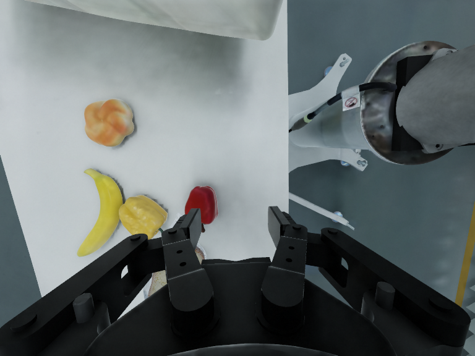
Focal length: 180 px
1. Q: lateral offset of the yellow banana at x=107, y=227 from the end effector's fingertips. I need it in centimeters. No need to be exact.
Left 26 centimeters
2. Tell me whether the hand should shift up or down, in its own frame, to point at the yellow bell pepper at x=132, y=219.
Down
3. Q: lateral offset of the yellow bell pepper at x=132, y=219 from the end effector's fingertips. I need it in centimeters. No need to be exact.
Left 19 centimeters
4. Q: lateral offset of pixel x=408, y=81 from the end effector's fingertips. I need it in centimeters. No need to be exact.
Right 33 centimeters
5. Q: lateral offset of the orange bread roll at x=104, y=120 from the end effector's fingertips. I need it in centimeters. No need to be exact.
Left 24 centimeters
